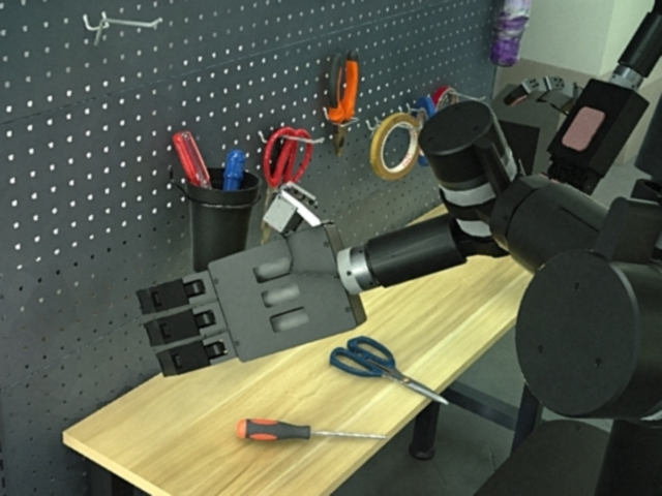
Prompt: How far from the camera would you say the tan brown tape at [377, 167] is?
A: 1.5 m B: 0.8 m
Response: A

Prompt: How far from the camera would you say the blue-handled scissors at [391, 362] is?
A: 2.6 m B: 1.3 m
Response: B

Prompt: How far from the camera would you say the red-handled scissors at [280, 164] is?
A: 1.3 m B: 0.4 m C: 2.2 m D: 0.7 m
Response: A

